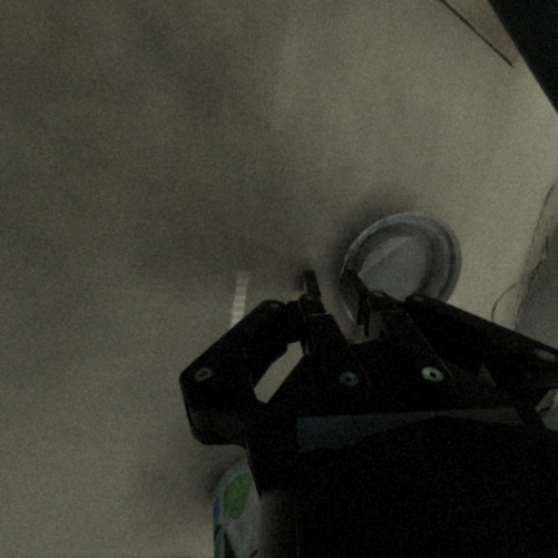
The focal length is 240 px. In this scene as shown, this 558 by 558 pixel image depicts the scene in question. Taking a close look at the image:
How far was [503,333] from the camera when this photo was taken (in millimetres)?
89

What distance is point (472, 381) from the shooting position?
0.076 metres

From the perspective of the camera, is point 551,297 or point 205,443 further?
point 551,297

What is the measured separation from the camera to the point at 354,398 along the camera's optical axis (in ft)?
0.219

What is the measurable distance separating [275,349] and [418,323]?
0.074 meters

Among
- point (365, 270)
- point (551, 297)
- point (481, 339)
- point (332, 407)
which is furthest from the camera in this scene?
point (551, 297)

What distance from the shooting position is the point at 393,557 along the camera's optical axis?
0.030 meters

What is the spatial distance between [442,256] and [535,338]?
0.275 meters

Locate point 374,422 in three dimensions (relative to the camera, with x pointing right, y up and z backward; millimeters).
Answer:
(25, -36, -63)

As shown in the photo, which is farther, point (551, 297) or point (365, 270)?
point (551, 297)

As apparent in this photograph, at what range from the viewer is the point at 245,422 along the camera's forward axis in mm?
76

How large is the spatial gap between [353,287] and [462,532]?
119mm

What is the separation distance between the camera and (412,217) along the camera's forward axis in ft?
0.512

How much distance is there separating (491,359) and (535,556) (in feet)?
0.255

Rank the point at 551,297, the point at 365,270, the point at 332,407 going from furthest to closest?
1. the point at 551,297
2. the point at 365,270
3. the point at 332,407

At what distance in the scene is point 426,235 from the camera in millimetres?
174

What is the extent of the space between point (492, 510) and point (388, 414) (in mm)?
35

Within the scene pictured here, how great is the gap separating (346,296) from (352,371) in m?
0.091

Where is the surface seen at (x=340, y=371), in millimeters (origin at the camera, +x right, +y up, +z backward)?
(20, -28, -74)

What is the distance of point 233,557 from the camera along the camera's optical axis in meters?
0.155

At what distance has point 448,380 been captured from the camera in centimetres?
6.8

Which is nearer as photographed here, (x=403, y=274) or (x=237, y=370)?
(x=237, y=370)

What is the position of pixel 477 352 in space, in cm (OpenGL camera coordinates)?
(8.8, -3.1, -10.1)
